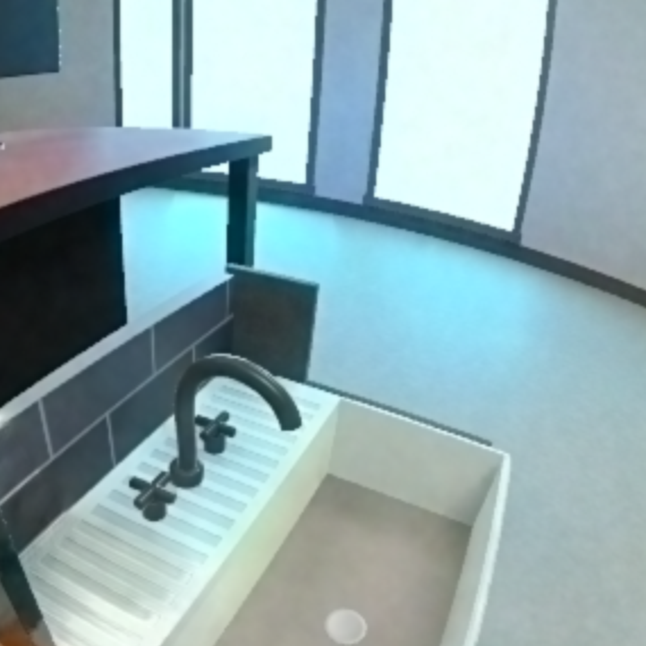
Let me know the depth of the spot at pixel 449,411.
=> 1.53 m.
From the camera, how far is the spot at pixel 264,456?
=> 0.41 m.
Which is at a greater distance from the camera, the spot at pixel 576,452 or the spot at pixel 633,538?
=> The spot at pixel 576,452.
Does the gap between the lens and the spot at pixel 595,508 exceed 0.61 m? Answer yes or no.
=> Yes.
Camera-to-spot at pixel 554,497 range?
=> 1.24 m.
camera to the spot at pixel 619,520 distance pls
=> 1.20 m.
